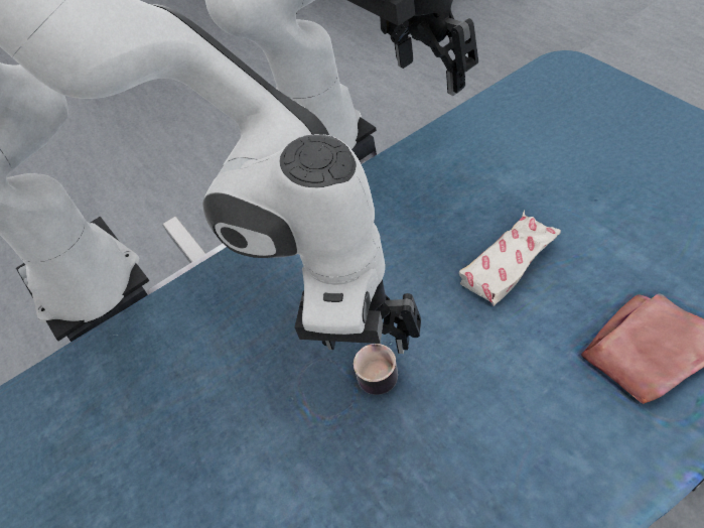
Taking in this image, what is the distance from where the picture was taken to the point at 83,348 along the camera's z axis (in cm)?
106.3

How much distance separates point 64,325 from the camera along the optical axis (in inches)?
42.86

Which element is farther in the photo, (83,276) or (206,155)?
(206,155)

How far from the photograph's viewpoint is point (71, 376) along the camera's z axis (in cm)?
103.3

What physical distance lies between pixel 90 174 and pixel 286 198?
2106 mm

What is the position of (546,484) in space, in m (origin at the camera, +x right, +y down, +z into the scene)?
(0.231, 0.261, 0.830)

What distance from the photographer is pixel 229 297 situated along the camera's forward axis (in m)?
1.08

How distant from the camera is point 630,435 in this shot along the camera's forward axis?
0.85 meters

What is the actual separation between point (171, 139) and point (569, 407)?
80.62 inches

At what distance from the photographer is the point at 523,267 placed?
3.250 feet

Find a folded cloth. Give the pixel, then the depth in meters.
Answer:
(675, 345), 0.898 meters

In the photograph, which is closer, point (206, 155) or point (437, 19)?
point (437, 19)

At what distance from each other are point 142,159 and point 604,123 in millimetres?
1812

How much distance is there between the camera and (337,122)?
3.955ft

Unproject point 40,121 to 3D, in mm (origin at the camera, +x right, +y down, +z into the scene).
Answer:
(-414, -190, 883)

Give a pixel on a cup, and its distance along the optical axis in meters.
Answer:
(383, 372), 0.949 meters

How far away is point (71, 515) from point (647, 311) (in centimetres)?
81.1

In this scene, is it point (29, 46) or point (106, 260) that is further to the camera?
point (106, 260)

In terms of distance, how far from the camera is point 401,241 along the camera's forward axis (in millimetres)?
1098
